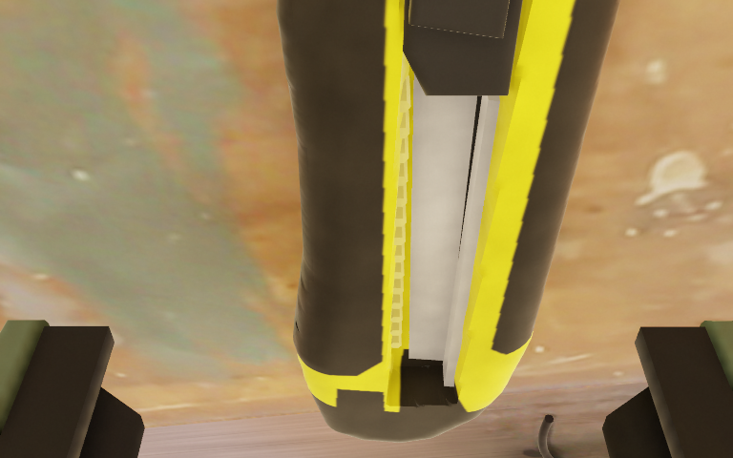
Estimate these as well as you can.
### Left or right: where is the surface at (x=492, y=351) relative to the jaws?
right

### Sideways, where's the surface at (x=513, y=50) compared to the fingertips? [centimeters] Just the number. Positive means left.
-1.5

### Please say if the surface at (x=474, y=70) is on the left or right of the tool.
right

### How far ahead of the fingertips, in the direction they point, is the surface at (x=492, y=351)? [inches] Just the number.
0.8

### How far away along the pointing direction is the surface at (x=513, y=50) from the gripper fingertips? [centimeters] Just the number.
0.9

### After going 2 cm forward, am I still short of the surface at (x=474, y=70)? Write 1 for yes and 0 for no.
0

